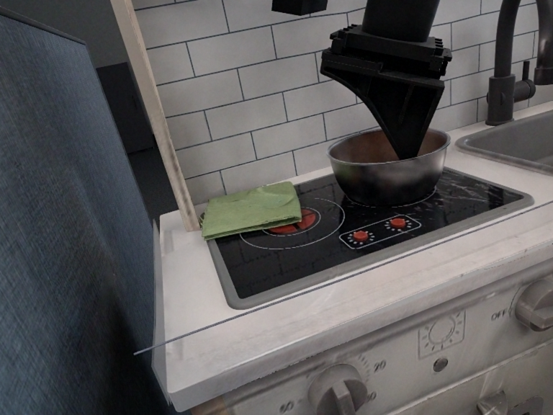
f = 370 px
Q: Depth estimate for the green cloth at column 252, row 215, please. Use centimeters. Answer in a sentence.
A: The distance from the camera to the green cloth at column 252, row 215 comes out to 38.2 centimetres.
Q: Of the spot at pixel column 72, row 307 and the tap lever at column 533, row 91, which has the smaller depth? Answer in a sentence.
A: In this photo, of the spot at pixel column 72, row 307 and the tap lever at column 533, row 91, the one closer to the camera is the spot at pixel column 72, row 307.
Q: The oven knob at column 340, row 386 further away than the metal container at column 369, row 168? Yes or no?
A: no
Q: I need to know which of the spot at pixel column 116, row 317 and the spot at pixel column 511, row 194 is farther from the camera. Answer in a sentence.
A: Measured from the camera, the farther of the spot at pixel column 116, row 317 and the spot at pixel column 511, row 194 is the spot at pixel column 116, row 317.
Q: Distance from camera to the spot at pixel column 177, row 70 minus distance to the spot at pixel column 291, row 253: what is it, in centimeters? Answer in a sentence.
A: Measured from the camera, the spot at pixel column 177, row 70 sits behind the spot at pixel column 291, row 253 by 9.7 centimetres.
